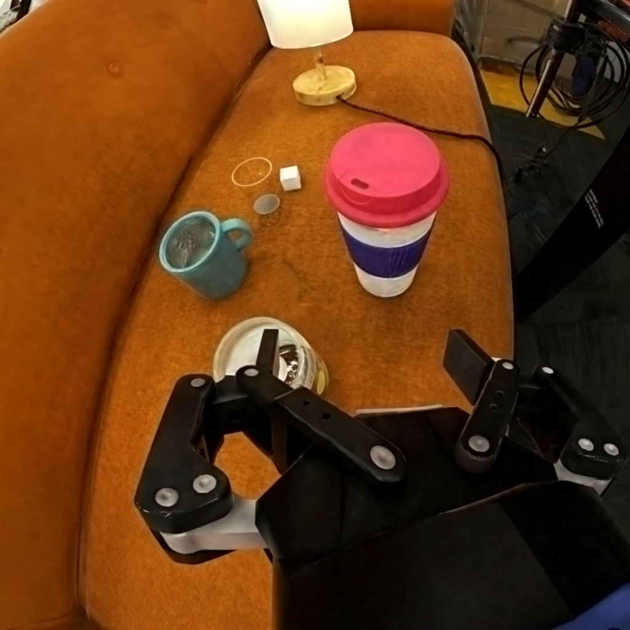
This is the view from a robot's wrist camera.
Can you tell how far the teal mug at column 214, row 256 is from the camera? Report lengths in cm. Return JSON. Answer: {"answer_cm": 33.4}
How far is the dark brown lamp cord at column 428, row 130 located from the table lamp at column 322, row 87? Report lengths in cm. Return JSON. Answer: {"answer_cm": 21.1}
Find the distance between the spot at column 600, row 478 and the camera. Report lengths in cm. Return JSON. Answer: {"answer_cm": 6.3}
Find the real distance, not the image one, between the spot at column 375, row 222 and the teal mug at column 214, row 256. Report lengths in cm. Return JSON. Answer: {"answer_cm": 19.2}
Does the table lamp at column 322, row 87 appear closer to the camera than the pink lid at column 368, row 165 in this picture? Return JSON. Answer: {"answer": false}
Looking at this photo, what's the depth of the dark brown lamp cord at column 428, row 130? Report lengths in cm. Return JSON. Answer: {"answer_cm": 43.4}
Estimate depth: the spot at column 424, row 148. Report lengths in cm. Return JSON. Answer: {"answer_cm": 20.3}
